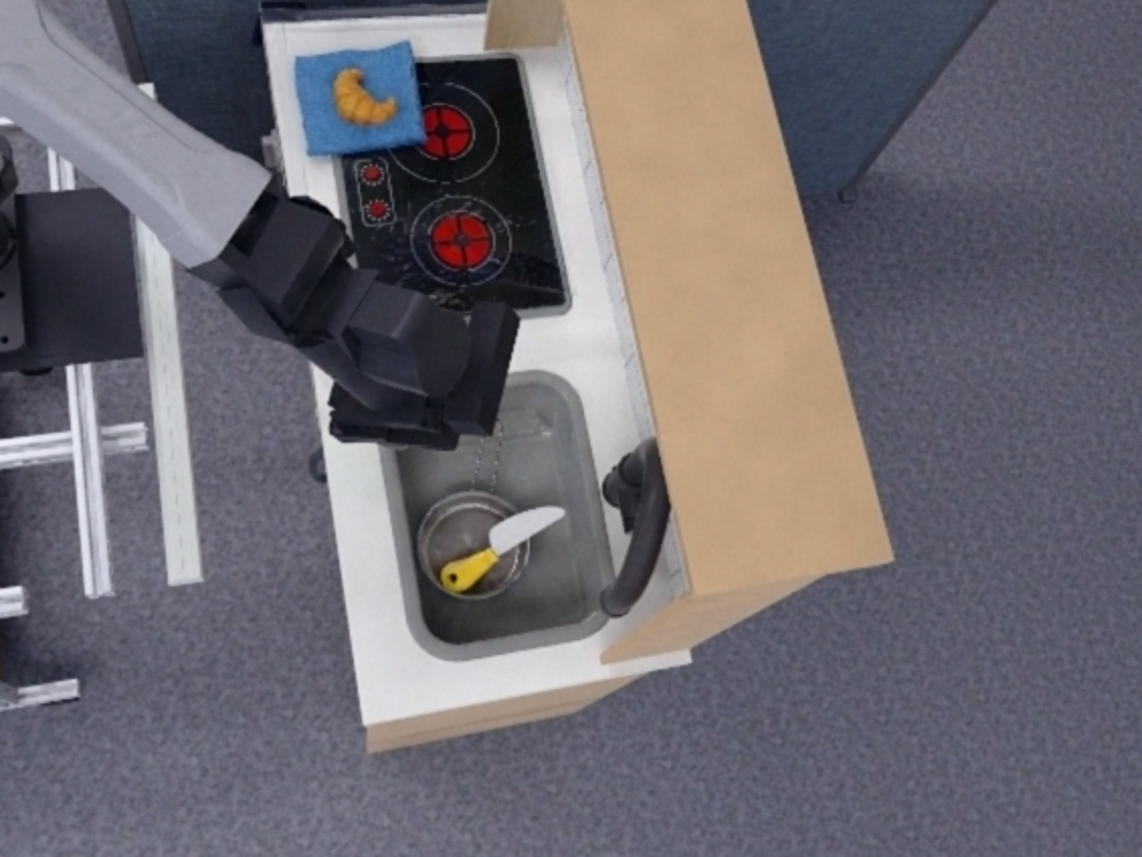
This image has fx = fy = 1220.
**Measure the width of the blue towel at (395, 79) from the image. Measure in inches. Format: JSON**
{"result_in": 4.3}

**Identify whichever of the tap spout at (653, 502) and the knife at (504, 536) lies farther from the camera. Format: JSON**
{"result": "knife"}

**Range to the croissant at (372, 110) (inches)? Format: JSON**
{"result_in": 44.3}

